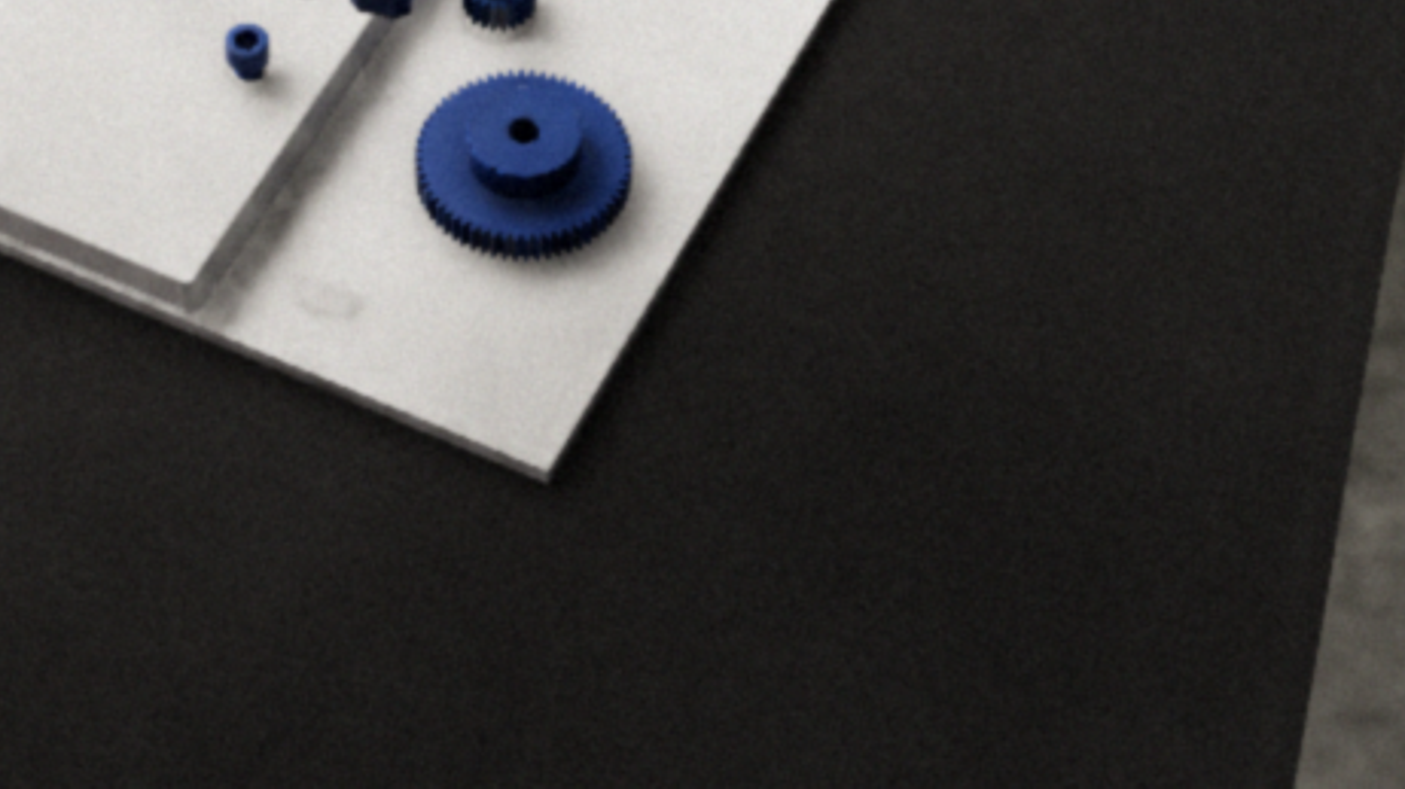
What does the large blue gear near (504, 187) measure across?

0.2 feet

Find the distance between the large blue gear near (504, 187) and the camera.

4.0 feet

